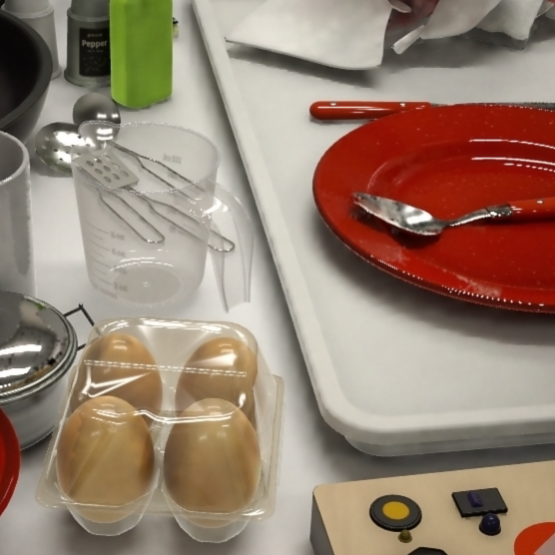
what is distance of the clear measuring cup near (146,240) to the camera
[mm]
I'd estimate 775 millimetres.
I need to know which of pixel (333,369) and the clear food carton near (223,421) is farther from the camera.
It's pixel (333,369).
If I'm looking through this camera, how far away is pixel (538,91)? [mm]
I'd say 1077 millimetres.
how far away is the green bottle near (131,53) from the camera in this shot
[mm]
Estimated at 1011 millimetres.
pixel (548,96) further from lens than pixel (503,490)
Return a boolean.
True
distance from camera to pixel (188,58)? [mm]
Maybe 1117 millimetres.
If you stretched a string from the clear food carton near (223,421) straight to the clear measuring cup near (146,240), how long would it be? [mm]
Somewhere around 184 millimetres.
I need the actual distance from pixel (188,58) to the green bottle near (131,53), not the on-screen one. [mm]
111 millimetres or so.
